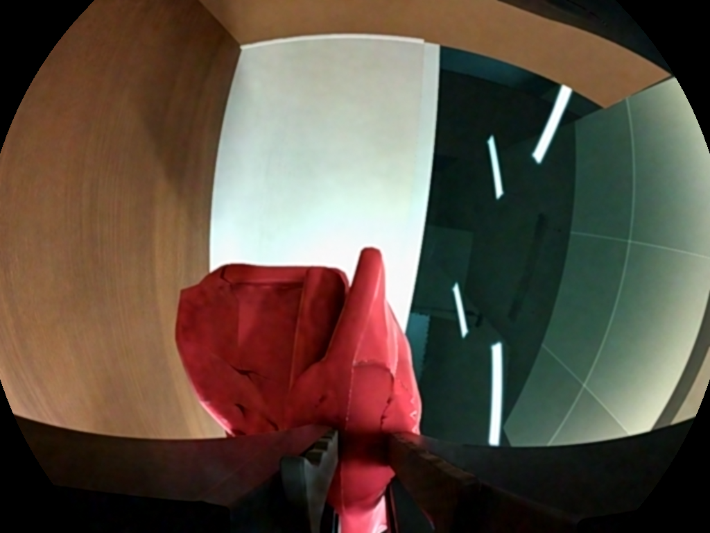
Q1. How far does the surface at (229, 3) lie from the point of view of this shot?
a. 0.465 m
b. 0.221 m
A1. b. 0.221 m

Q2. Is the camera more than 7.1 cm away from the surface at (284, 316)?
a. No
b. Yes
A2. b. Yes

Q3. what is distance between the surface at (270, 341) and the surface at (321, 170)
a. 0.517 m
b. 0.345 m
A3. b. 0.345 m

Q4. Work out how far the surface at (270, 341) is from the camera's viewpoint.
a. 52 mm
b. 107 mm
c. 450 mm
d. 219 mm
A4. b. 107 mm

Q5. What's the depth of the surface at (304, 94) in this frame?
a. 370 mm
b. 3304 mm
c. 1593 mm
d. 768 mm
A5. a. 370 mm

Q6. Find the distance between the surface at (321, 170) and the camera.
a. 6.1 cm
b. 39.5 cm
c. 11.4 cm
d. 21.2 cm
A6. b. 39.5 cm

